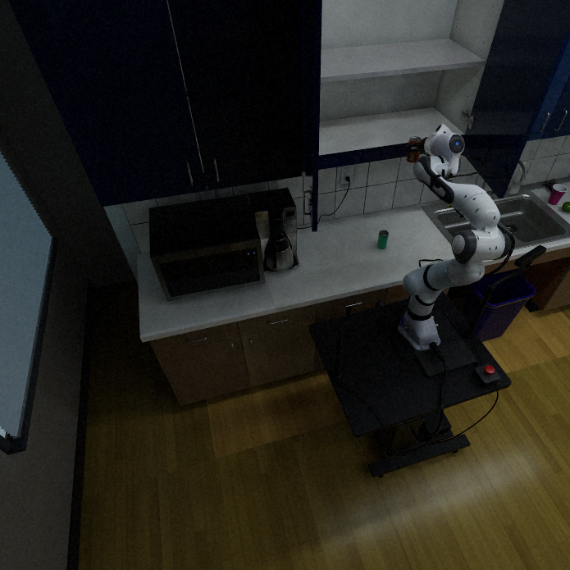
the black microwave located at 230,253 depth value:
2.01 m.
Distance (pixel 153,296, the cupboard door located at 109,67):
1.09 m.
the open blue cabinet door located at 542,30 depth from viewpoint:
1.40 m.
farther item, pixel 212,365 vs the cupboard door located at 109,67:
Pixel 212,365.
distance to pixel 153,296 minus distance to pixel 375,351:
0.31 m.
